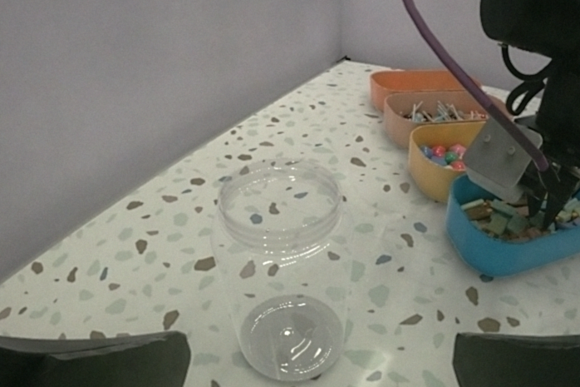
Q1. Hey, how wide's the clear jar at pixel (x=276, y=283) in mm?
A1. 63 millimetres

